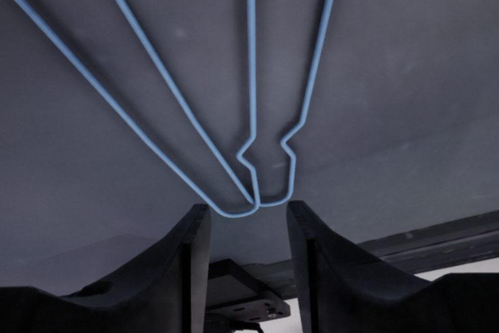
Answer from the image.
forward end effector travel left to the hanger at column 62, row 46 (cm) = 8.9
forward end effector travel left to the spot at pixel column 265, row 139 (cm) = 9.7
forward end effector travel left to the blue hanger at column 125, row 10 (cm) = 9.4
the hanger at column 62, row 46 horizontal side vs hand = left
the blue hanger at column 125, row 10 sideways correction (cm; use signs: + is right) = -5.6
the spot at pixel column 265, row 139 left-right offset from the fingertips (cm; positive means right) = +1.6
